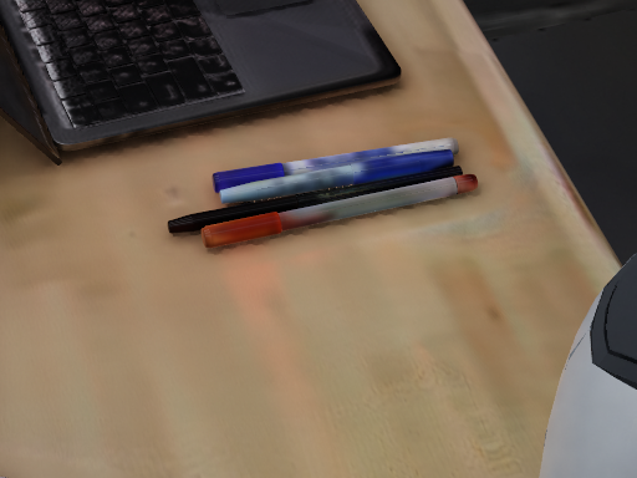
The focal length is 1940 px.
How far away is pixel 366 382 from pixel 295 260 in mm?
100

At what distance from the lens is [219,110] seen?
1.12 meters

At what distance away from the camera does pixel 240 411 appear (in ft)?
3.12

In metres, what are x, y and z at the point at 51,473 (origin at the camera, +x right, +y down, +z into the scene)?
(-0.126, 0.111, 0.921)

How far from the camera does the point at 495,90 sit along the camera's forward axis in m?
1.15

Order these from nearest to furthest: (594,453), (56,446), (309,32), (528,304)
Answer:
(594,453)
(56,446)
(528,304)
(309,32)

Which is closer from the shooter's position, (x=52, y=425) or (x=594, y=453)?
(x=594, y=453)

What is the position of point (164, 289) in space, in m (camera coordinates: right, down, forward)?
(-0.081, 0.026, 1.021)

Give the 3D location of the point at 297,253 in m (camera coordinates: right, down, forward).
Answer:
(-0.011, 0.008, 1.042)

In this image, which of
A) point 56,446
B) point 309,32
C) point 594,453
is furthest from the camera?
point 309,32

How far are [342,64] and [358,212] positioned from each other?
13.3 centimetres

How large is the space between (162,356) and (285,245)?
0.10 meters

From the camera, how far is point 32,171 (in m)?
1.10

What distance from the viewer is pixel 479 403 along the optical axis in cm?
95.3

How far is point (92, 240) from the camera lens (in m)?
1.05

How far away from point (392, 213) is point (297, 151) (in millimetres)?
77

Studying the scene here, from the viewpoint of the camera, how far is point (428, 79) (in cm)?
116.3

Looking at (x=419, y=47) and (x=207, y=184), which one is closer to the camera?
(x=207, y=184)

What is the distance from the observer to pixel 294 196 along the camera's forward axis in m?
1.06

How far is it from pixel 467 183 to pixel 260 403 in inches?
7.74

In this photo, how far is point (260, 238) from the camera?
3.450 feet

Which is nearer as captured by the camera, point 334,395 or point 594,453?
point 594,453

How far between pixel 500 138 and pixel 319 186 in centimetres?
11.6
